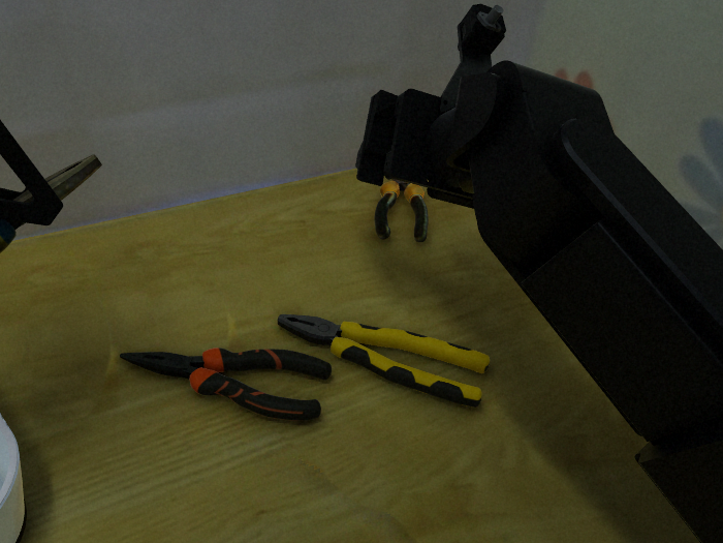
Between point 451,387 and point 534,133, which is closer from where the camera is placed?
point 534,133

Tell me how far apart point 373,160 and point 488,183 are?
0.127m

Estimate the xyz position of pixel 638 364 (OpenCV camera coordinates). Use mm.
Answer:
(133, 45, 308)

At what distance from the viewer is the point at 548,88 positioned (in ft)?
1.136

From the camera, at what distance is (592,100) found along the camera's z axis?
1.174 feet

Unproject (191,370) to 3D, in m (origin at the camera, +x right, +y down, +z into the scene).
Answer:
(-0.131, 0.076, 0.462)

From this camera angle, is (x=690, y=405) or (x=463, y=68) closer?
(x=690, y=405)

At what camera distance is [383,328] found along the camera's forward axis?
512 mm

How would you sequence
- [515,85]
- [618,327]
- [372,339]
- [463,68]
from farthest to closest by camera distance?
[372,339] > [463,68] > [515,85] > [618,327]

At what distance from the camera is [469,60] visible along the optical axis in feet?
1.474

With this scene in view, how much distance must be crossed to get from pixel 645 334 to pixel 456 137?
156 millimetres

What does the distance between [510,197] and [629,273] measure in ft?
0.228

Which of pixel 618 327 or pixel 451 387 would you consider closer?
pixel 618 327

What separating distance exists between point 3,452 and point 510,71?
1.251ft

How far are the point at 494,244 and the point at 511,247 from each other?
10 mm

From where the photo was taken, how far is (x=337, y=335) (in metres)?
0.513

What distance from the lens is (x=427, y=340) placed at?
50.5cm

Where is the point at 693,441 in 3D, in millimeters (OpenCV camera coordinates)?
(152, 78, 296)

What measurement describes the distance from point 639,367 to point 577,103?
0.480 ft

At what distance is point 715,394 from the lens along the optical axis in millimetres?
286

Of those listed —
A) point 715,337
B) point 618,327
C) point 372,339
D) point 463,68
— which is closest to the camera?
point 715,337

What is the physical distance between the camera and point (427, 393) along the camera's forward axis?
0.477 meters

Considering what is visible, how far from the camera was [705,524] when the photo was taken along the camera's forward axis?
0.300m
